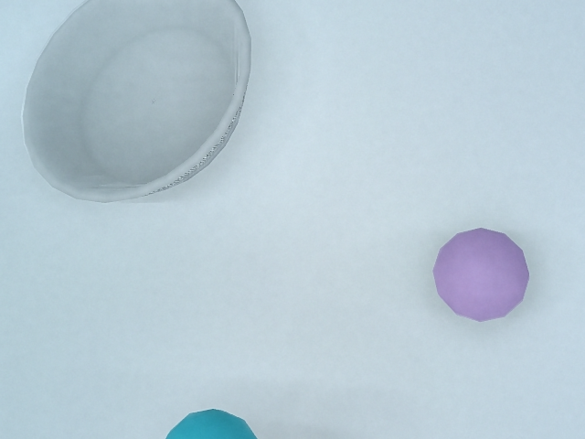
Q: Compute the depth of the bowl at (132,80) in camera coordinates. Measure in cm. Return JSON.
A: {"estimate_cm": 28.3}
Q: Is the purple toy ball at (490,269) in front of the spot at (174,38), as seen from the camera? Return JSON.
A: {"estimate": true}
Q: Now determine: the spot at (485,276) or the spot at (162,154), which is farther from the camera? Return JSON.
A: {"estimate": "spot at (162,154)"}
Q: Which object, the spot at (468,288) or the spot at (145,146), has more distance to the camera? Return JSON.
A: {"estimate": "spot at (145,146)"}
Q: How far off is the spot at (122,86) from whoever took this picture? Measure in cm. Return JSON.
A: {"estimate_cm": 28.4}
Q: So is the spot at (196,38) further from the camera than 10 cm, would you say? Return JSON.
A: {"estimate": true}
